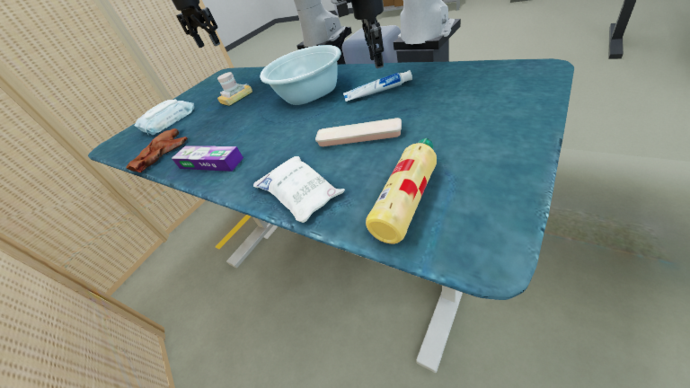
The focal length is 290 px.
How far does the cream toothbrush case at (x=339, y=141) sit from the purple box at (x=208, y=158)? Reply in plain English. I'd say 13.2 inches.
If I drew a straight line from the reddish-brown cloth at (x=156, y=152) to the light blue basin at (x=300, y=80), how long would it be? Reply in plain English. I get 19.1 inches.
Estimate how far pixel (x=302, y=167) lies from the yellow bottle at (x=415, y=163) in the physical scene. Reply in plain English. About 9.8 inches, straight-line.
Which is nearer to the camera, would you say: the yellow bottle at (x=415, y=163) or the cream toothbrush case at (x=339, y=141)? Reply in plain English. Going with the yellow bottle.
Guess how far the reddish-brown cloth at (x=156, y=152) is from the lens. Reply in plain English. That's 34.5 inches.
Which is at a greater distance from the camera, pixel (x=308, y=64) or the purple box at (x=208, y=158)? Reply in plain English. Pixel (x=308, y=64).
